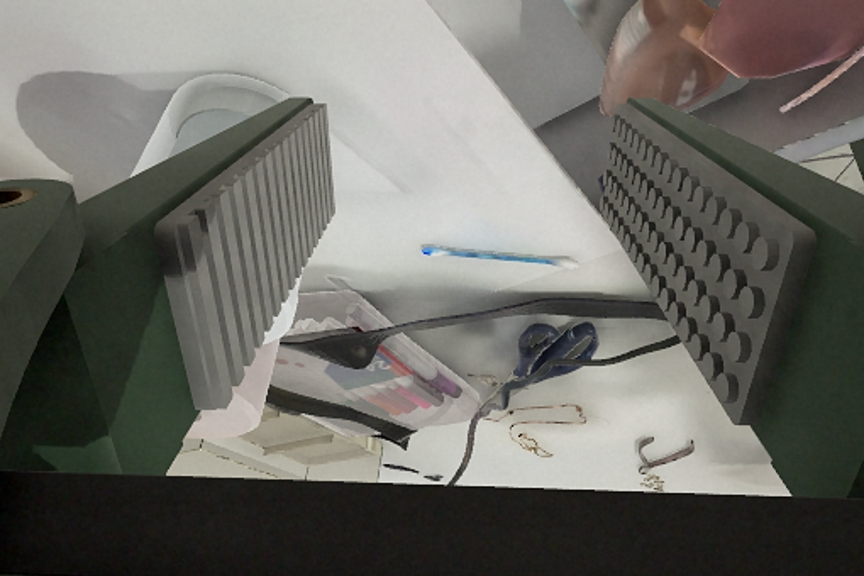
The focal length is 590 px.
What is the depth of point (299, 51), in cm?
22.4
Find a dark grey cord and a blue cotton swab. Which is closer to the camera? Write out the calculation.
Dark grey cord: at (471, 426), depth ≈ 45.8 cm
Blue cotton swab: at (571, 261), depth ≈ 30.9 cm
Compare the depths: 30.9 < 45.8
Closer to the camera: blue cotton swab
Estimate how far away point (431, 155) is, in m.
0.26
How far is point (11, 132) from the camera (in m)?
0.28
